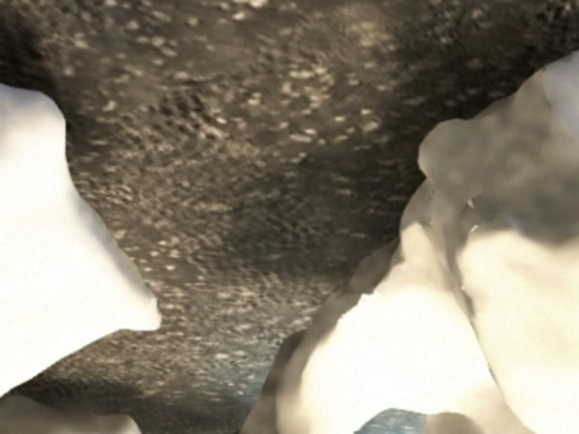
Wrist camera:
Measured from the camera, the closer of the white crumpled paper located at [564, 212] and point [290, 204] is the white crumpled paper located at [564, 212].
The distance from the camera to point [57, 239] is 183 mm.
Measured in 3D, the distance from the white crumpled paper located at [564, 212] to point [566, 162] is 8 mm.
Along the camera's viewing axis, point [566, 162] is 169 mm out.
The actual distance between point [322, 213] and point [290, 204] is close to 7 mm.
